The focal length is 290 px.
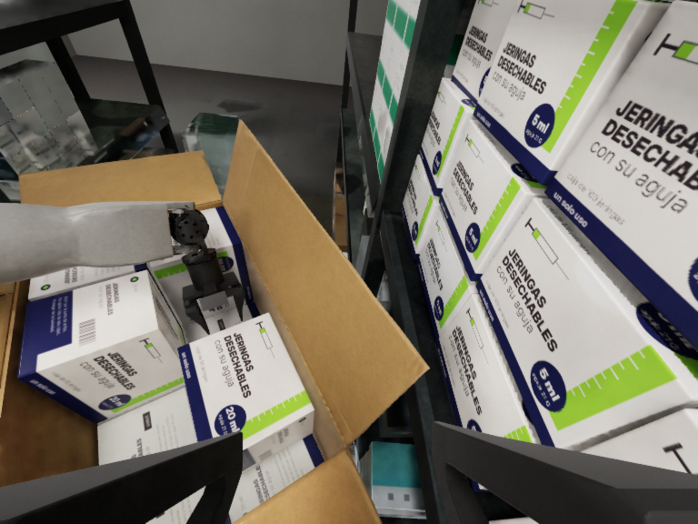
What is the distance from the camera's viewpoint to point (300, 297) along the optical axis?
1.560 ft

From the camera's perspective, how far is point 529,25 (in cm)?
31.3

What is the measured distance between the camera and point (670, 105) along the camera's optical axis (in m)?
0.19

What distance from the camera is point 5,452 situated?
1.207 feet

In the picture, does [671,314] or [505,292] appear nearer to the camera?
[671,314]

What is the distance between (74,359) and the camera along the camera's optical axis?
1.471 feet

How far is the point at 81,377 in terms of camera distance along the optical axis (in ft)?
1.57

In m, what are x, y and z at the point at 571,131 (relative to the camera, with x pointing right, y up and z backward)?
(0.190, 0.112, -0.251)

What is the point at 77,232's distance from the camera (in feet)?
1.31

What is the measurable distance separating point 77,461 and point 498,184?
782mm

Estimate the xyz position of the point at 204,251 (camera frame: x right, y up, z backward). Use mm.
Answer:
(-261, 19, -529)

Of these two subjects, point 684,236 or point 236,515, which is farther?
point 236,515

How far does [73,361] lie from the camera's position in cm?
45.0

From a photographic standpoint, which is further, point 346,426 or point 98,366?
point 98,366

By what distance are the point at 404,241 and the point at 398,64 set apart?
458mm

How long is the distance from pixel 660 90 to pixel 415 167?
503mm

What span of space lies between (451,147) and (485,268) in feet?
0.72

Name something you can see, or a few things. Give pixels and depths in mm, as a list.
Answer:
- white syringe box (261, 385): 525 mm
- large brown cardboard box (318, 305): 438 mm
